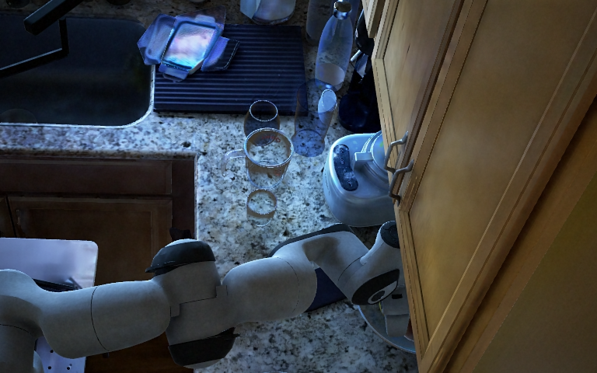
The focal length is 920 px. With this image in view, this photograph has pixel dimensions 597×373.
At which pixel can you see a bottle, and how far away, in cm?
[340, 34], 227.3 cm

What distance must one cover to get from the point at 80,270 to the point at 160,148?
0.367m

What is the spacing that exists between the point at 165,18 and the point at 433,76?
50.74 inches

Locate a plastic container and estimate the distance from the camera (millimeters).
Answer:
(200,29), 2477 millimeters

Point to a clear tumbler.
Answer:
[267,203]

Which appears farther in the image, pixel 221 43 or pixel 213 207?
pixel 221 43

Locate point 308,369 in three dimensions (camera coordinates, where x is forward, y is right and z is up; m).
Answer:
(1.958, 0.021, -0.389)

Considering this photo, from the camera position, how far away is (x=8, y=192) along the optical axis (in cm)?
239.6

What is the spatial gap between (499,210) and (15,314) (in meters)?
0.855

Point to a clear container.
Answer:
(305, 138)

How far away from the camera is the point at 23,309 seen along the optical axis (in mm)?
1520

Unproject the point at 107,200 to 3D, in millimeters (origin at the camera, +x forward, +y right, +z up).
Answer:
(2435, -504, -38)

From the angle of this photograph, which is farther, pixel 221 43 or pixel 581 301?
pixel 221 43

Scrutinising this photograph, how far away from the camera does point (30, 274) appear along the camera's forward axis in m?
2.069

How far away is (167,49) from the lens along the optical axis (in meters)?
2.420

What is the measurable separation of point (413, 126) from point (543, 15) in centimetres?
49.5

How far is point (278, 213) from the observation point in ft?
7.184

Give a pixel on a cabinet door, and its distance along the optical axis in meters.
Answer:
(472, 183), 1.212 meters

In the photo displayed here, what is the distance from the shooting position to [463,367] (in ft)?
4.203

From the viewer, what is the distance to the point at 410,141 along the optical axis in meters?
1.491

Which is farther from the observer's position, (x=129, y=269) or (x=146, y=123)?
(x=129, y=269)

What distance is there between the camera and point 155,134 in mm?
2288

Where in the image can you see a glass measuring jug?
[271, 151]
